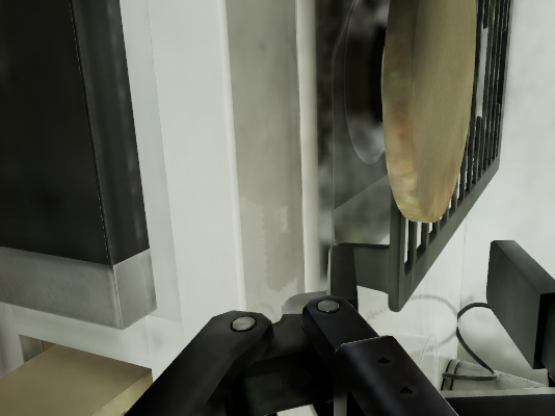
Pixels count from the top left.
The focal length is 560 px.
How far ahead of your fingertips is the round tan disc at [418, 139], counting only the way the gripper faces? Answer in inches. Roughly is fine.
Roughly 5 inches
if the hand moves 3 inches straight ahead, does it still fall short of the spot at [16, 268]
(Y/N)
Y
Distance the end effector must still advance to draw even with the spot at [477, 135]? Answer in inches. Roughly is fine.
Roughly 16 inches
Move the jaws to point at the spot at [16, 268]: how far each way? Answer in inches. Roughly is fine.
8 inches left / 3 inches down
